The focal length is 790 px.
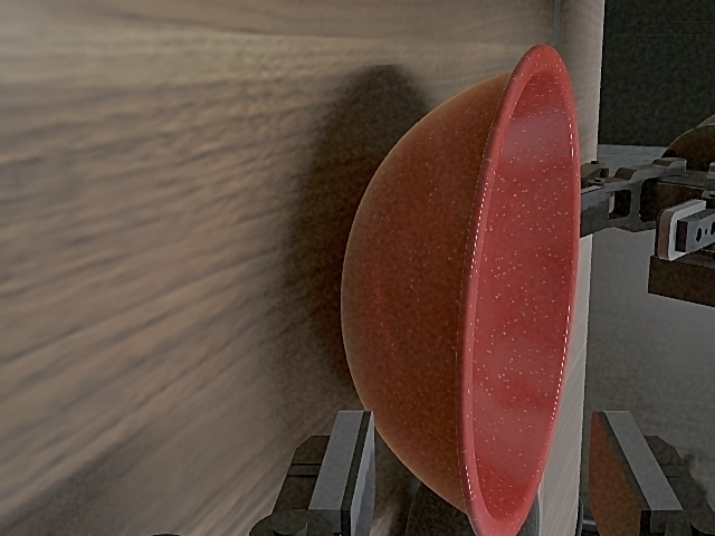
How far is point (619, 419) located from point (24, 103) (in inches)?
4.74

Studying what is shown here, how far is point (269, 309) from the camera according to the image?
0.214 m

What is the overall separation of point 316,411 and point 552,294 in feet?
0.429

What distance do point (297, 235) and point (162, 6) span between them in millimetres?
78

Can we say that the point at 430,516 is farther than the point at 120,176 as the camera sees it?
Yes

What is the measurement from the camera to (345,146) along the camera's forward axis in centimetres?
24.5

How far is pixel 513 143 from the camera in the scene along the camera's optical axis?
30.0 cm

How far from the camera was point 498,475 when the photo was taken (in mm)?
285

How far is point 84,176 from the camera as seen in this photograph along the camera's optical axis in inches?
5.90

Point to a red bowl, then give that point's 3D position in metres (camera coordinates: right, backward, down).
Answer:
(411, 308), at (0.014, -0.205, 0.011)

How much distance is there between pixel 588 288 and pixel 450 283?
1.961 ft

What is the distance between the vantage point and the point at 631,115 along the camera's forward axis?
5.758 feet

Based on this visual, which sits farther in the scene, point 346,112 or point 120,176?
point 346,112

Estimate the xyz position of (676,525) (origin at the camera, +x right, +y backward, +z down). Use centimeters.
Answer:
(4.7, -11.5, 3.8)

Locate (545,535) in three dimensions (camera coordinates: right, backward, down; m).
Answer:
(0.157, -0.655, 0.223)

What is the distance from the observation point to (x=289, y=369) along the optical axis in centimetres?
22.8

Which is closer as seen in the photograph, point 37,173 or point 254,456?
point 37,173

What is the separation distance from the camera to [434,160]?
21.4 cm
